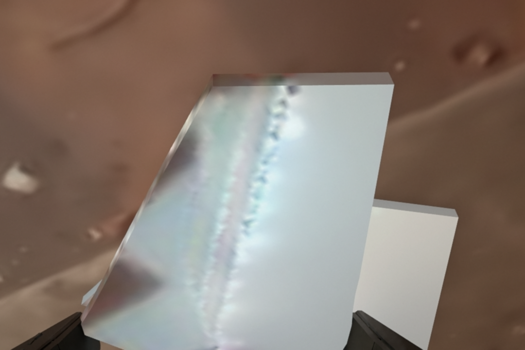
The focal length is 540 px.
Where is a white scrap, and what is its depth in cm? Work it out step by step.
Position in the image: (288, 173)
Opposite edges: (147, 191), (367, 231)
Size in the image = √((367 - 147)² + (231 - 191)²) = 224 px
Actual size ≈ 3.3 cm
Distance = focal length · actual size / size in the image = 540 · 3.3 / 224 = 8.0 cm
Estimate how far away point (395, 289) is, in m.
0.148
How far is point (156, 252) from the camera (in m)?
0.083
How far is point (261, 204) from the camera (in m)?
0.077
